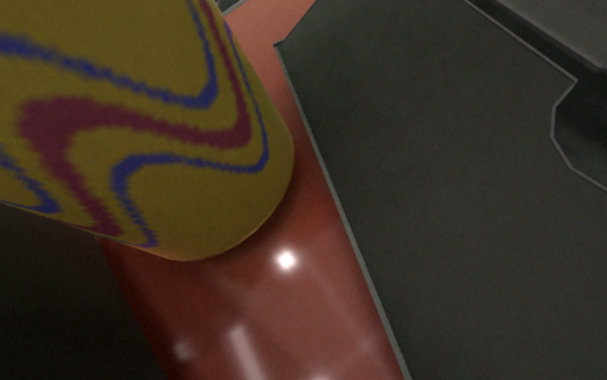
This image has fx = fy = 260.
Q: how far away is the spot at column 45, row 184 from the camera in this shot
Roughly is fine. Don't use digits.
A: Five centimetres
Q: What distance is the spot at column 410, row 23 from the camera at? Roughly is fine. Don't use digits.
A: Seven centimetres
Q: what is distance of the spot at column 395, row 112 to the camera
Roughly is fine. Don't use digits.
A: Six centimetres
